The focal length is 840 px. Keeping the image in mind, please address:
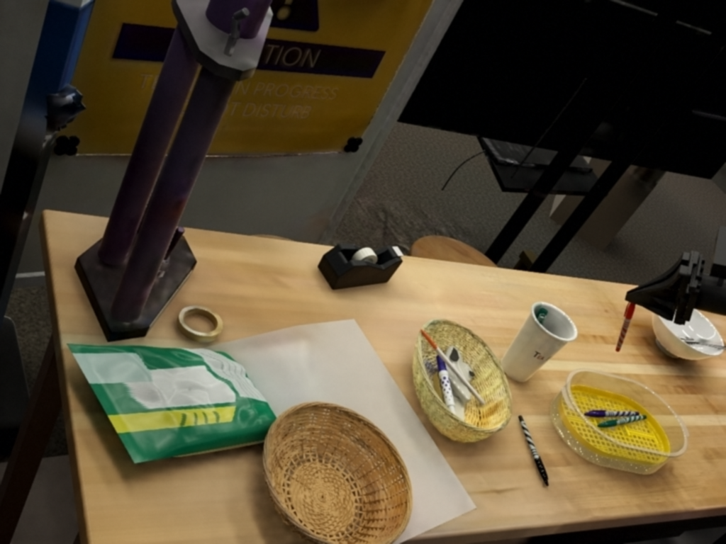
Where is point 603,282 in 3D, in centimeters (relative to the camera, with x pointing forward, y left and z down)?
(194.7, -55.7, 2.4)

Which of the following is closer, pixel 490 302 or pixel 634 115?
pixel 490 302

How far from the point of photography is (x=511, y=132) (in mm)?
2794

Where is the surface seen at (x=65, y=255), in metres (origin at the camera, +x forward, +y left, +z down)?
(1.237, 0.437, -0.024)

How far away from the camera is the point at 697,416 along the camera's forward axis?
169.8cm

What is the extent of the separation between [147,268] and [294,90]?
115.4cm

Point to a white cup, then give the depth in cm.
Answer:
(528, 358), 146.8 cm

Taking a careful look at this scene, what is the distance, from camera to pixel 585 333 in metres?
1.740

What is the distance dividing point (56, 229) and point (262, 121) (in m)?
0.983

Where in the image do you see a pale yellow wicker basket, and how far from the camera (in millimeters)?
(426, 390), 1299 millimeters

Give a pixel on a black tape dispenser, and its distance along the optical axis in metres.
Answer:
[352, 264], 1.442 metres

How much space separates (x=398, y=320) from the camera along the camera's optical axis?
148.5cm

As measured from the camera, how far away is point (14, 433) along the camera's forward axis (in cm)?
195.6

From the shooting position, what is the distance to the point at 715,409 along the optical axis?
1.751 m

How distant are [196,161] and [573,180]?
93.51 inches

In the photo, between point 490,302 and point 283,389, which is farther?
point 490,302

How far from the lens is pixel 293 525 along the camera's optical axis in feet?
3.270

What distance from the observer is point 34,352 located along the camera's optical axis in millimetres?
2263

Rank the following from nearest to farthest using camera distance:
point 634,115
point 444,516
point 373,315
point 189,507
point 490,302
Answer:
point 189,507, point 444,516, point 373,315, point 490,302, point 634,115

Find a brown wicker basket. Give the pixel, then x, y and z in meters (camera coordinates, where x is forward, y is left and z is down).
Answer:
(278, 431), at (1.110, 0.112, 0.210)

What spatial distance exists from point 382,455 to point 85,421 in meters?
0.395

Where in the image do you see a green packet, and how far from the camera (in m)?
(183, 387), 1.088 m
